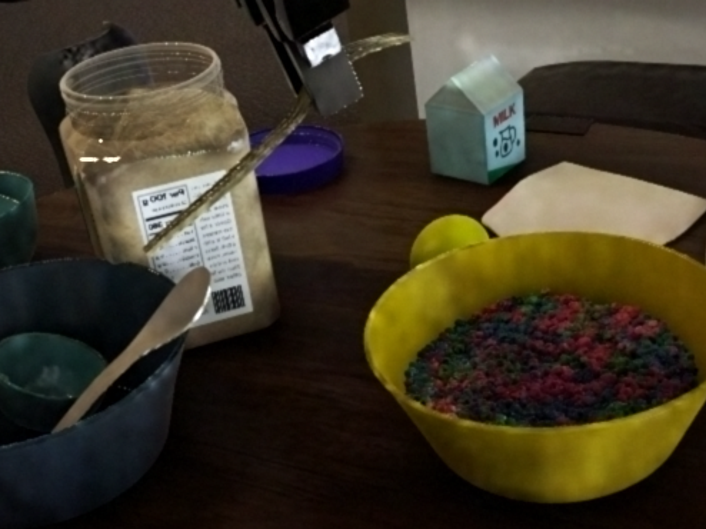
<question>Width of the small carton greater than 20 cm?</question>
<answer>No</answer>
